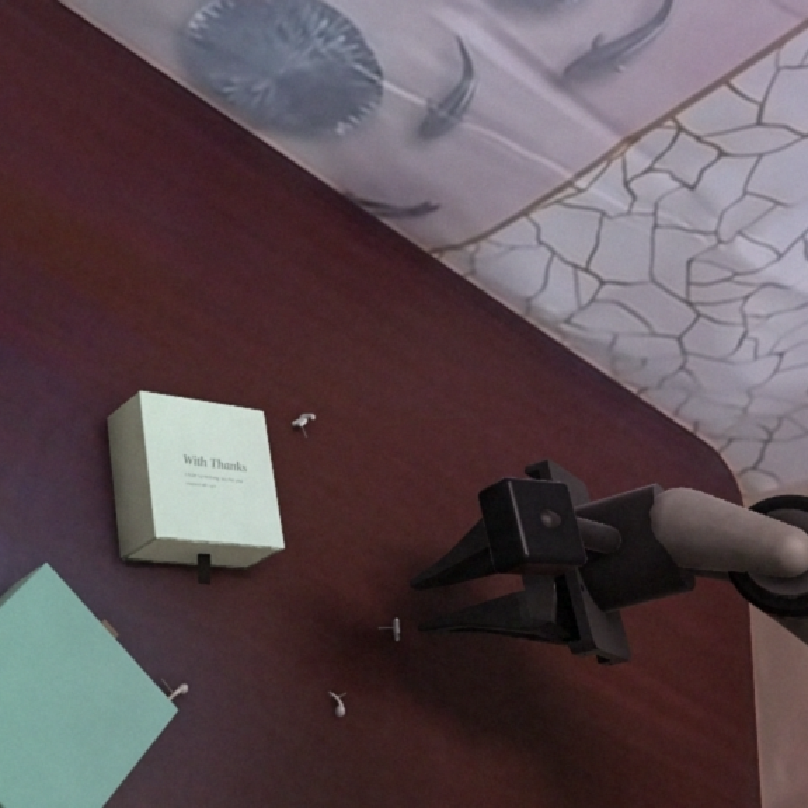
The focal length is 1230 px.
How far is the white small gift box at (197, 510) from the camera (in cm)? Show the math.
Actual size ≈ 9.7 cm
Opposite edges: (187, 398), (205, 583)
Apparent size = sqrt((205 - 187)^2 + (583 - 398)^2) = 186 px
Depth = focal length * actual size / apparent size = 1230 * 9.7 / 186 = 64.1 cm
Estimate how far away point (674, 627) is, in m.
0.870
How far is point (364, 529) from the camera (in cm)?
73.7
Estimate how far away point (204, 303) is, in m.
0.739
